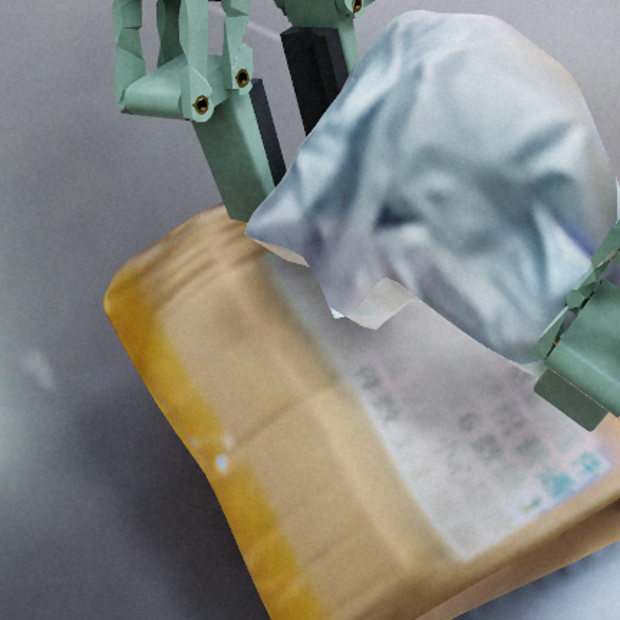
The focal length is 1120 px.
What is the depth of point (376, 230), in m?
0.34
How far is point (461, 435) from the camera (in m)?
0.39
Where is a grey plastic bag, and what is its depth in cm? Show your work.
Location: (491, 226)
Edge pixels: (373, 328), (556, 60)
Span in pixels = sqrt((556 - 373)**2 + (328 - 60)**2) = 325 px
Real span ~ 10.7 cm
Distance = focal length * real span / span in pixels = 1120 * 10.7 / 325 = 36.9 cm
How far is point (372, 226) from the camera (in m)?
0.34
